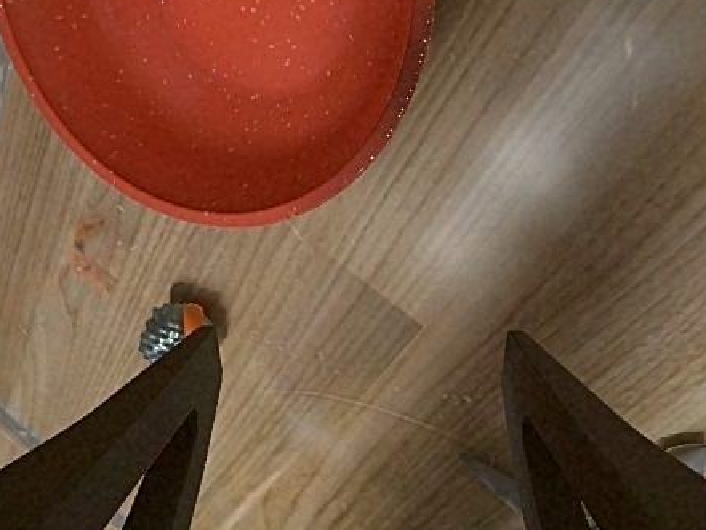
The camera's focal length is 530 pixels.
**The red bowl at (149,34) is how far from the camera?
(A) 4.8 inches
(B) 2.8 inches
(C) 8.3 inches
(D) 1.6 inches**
C

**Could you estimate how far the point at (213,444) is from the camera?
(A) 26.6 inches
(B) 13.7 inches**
B

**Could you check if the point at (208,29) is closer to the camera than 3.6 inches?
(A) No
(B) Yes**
A

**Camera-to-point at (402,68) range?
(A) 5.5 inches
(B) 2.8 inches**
A

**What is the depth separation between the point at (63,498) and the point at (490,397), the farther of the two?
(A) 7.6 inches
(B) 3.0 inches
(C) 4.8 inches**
A

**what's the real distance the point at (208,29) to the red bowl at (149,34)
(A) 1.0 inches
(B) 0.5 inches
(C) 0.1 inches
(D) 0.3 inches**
A

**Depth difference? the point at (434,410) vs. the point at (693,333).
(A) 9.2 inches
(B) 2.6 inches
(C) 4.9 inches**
B

